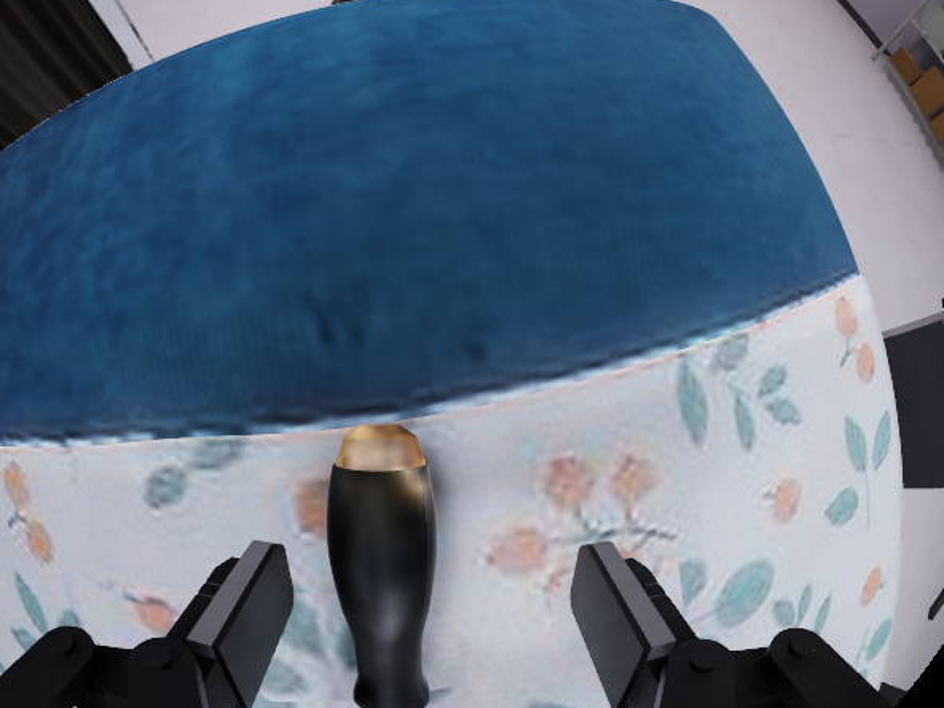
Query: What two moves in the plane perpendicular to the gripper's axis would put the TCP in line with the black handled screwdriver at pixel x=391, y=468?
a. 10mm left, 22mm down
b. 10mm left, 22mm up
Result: b.
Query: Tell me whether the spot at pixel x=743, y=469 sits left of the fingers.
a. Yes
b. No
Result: b.
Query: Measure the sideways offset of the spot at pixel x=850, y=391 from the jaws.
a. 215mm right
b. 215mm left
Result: a.
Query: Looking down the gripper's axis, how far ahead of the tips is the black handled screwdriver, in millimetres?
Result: 20mm.
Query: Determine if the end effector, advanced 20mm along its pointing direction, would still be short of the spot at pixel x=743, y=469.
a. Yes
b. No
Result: a.
